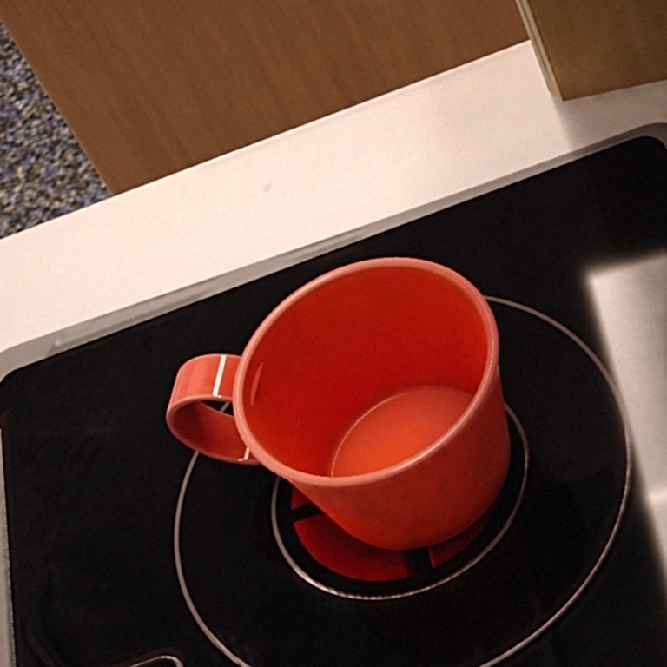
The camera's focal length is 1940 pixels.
The range from the camera to the red cup near x=314, y=386 is 43.8 centimeters.
The spot at x=456, y=317 is at a depth of 42.4 centimeters.
The z-distance from the camera to the spot at x=227, y=465 is 45.6 centimeters.
Relative to the camera, the spot at x=371, y=474 sits at a depth of 39.0 centimeters.
Checking the spot at x=143, y=68 against the spot at x=46, y=408, the farther from the camera turns out to be the spot at x=143, y=68.
The camera is separated from the spot at x=391, y=236 by 48.3 centimeters.
The distance from the camera to the spot at x=438, y=114 comes out to 50.9 centimeters.
